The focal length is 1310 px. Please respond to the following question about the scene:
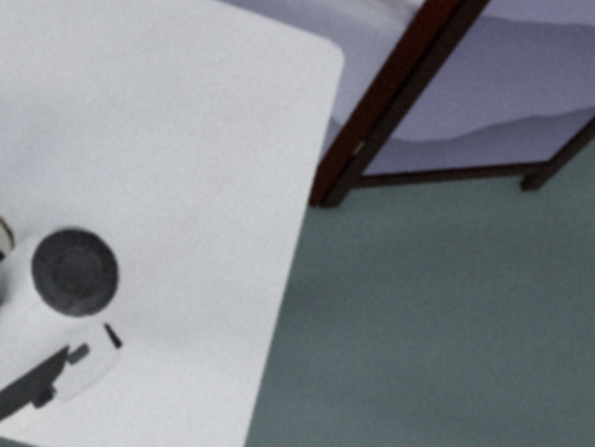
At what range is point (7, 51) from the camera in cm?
157.6

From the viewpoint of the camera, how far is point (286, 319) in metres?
2.397

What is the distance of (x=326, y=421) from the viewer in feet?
7.701

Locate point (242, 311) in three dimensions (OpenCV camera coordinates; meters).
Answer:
(-0.064, 0.102, 1.532)

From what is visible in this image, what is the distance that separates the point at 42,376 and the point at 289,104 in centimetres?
71.2

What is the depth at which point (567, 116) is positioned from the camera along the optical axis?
2287 mm

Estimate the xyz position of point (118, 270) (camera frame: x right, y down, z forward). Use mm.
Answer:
(-138, 36, 1011)

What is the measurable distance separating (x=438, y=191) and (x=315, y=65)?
3.088ft

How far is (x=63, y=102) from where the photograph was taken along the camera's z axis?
1570mm

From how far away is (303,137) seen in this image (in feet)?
5.351

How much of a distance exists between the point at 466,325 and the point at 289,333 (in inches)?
13.72

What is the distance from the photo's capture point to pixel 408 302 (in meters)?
2.468

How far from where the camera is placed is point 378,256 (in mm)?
2487

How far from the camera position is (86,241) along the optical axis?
0.999 meters

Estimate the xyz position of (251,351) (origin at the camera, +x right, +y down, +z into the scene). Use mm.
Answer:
(-54, 148, 1517)

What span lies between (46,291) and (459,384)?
156.2 centimetres

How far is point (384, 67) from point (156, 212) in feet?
1.881

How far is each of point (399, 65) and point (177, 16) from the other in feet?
1.444
